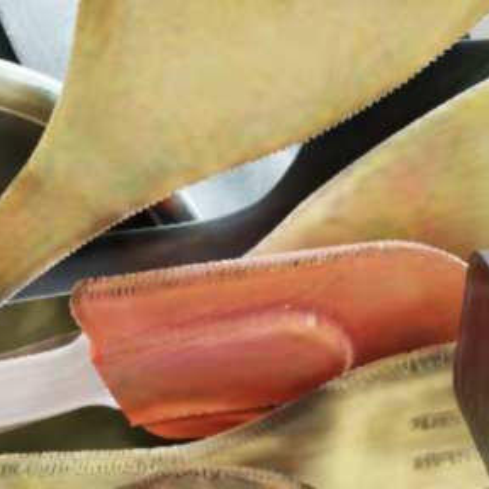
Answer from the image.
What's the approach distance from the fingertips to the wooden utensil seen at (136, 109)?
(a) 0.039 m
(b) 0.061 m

a

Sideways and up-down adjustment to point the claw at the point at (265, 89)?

0.019 m right, 0.017 m up

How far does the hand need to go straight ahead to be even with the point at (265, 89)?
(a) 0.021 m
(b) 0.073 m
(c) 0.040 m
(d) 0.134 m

c

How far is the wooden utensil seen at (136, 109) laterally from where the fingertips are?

0.004 m left

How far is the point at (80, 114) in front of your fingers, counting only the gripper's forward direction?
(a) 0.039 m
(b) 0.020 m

a

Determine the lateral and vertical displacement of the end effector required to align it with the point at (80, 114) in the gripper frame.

0.014 m left, 0.013 m up

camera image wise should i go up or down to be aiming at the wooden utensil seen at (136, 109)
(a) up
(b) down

a

